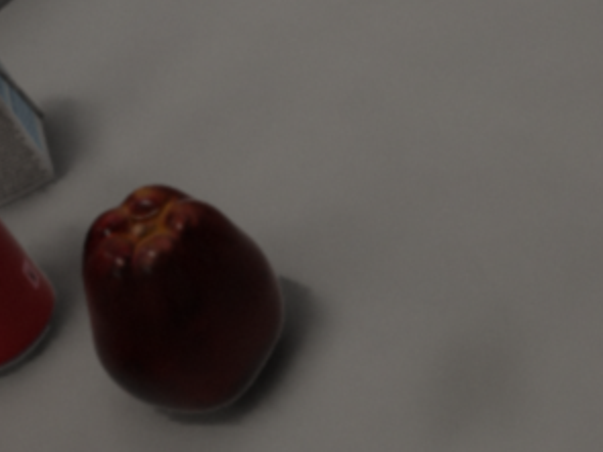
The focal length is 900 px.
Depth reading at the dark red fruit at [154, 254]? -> Approximately 30.2 cm
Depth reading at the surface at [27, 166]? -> Approximately 47.5 cm
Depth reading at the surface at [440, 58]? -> Approximately 46.1 cm
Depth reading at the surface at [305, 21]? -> Approximately 52.5 cm
